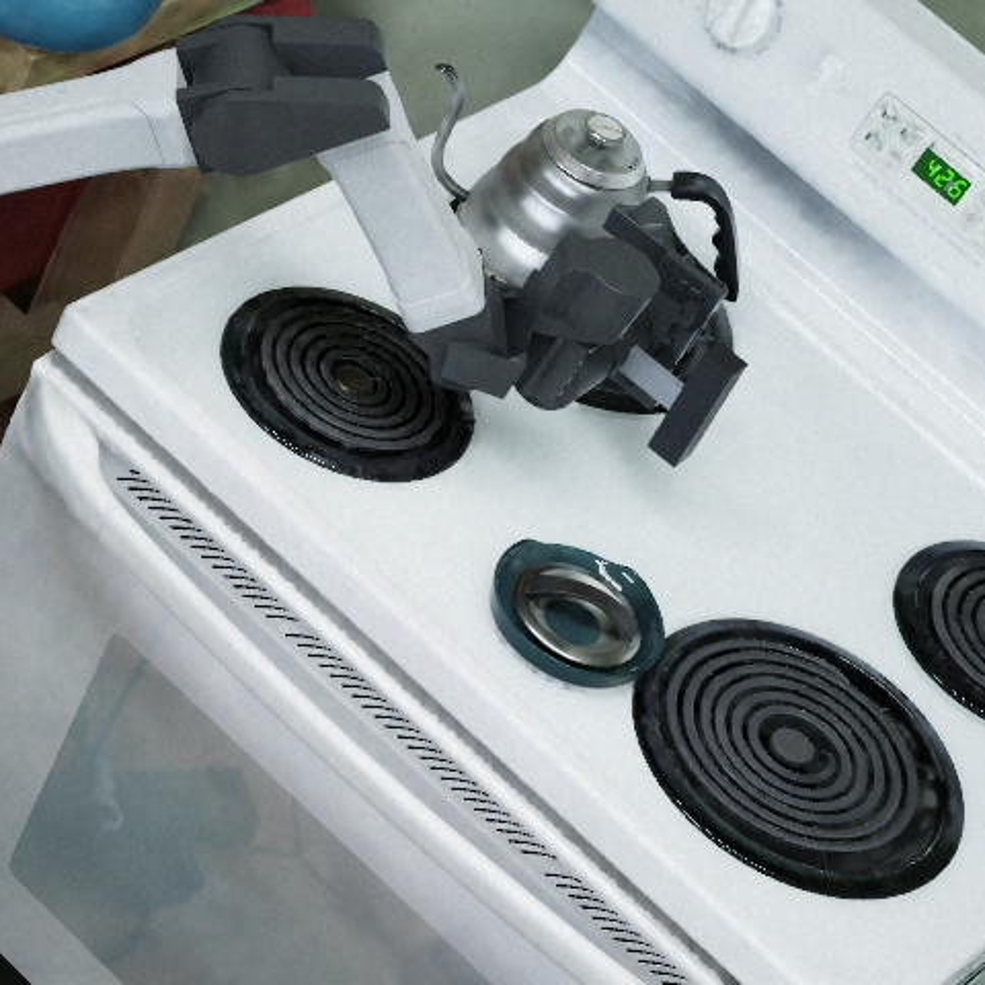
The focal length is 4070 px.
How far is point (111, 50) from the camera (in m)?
3.129
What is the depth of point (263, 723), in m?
2.856
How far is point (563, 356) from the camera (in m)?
2.760
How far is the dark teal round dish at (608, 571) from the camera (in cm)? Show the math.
Real size ≈ 12.8 cm
Opposite edges: (490, 583), (661, 650)
Size in the image = √((661 − 490)² + (650 − 583)²) = 184 px
Distance from the camera = focal length × real size ÷ size in the image = 4070 × 12.8 ÷ 184 = 283.1 cm
